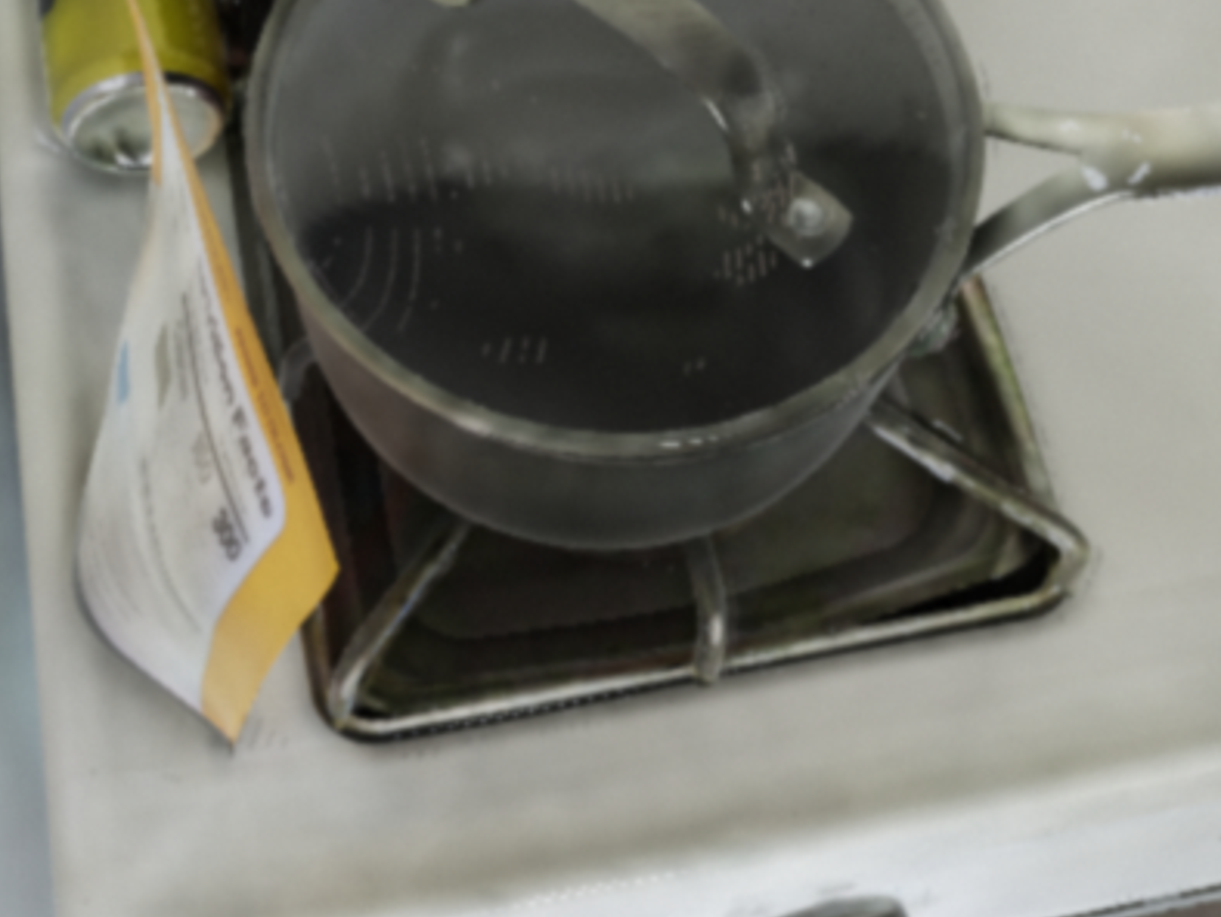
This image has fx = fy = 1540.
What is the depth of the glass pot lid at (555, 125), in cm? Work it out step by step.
Real span ≈ 16.6 cm
Endpoints: (255, 52), (972, 228)
Apparent span = √((972 - 255)² + (228 - 52)²) = 738 px
Depth = focal length · real span / apparent span = 1540 · 16.6 / 738 = 34.6 cm
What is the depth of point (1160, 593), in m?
0.44
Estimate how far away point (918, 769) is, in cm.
41.1
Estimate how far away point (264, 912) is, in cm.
39.8
